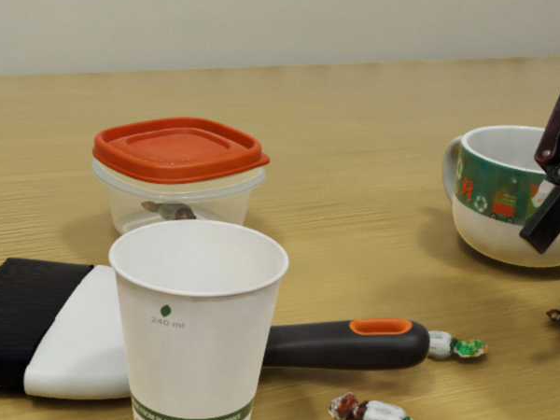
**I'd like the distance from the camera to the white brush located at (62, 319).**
0.564 m

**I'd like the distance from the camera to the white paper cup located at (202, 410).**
0.474 m

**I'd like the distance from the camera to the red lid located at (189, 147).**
0.724 m

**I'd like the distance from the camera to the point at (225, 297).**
0.444 m

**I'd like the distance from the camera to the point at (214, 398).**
0.473 m

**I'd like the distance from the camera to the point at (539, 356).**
0.626 m

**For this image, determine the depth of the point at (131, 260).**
0.500 m

